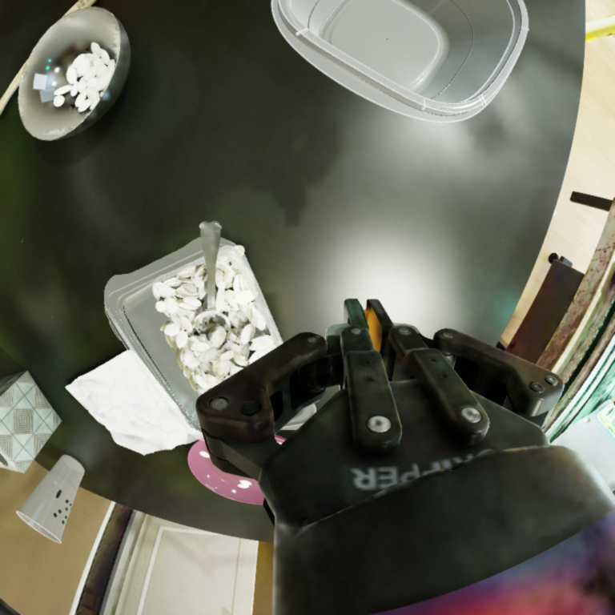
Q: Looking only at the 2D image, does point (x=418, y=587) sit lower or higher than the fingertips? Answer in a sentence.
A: In the 2D image, point (x=418, y=587) appears lower than the fingertips.
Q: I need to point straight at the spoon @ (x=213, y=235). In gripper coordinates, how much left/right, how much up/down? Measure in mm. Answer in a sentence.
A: Aligning the claw with the spoon @ (x=213, y=235) in the gripper's frame takes 88 millimeters left and 41 millimeters up.
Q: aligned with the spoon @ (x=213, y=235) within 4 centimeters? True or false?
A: false
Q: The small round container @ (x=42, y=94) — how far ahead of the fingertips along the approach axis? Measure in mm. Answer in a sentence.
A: Only counting the approach direction, the small round container @ (x=42, y=94) is forward of the fingertip plane by 71 millimeters.
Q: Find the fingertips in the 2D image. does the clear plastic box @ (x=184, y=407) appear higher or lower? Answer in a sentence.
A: In the 2D image, the clear plastic box @ (x=184, y=407) appears lower than the fingertips.
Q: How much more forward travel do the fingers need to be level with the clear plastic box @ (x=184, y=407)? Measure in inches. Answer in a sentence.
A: In the pointing direction, the distance still to close between the jaws and the clear plastic box @ (x=184, y=407) is 2.3 inches.
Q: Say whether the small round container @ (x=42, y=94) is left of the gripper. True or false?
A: true
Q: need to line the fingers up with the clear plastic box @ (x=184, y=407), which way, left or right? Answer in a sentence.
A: To center on the clear plastic box @ (x=184, y=407), the arm must translate left.
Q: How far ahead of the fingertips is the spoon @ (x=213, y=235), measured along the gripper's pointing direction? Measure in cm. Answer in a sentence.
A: Projected onto the approach axis, the distance from the fingertips to the spoon @ (x=213, y=235) comes to 3.1 centimeters.
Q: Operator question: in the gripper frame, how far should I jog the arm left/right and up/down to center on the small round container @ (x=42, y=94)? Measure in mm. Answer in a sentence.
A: Aligning the claw with the small round container @ (x=42, y=94) in the gripper frame takes 281 millimeters left and 196 millimeters up.
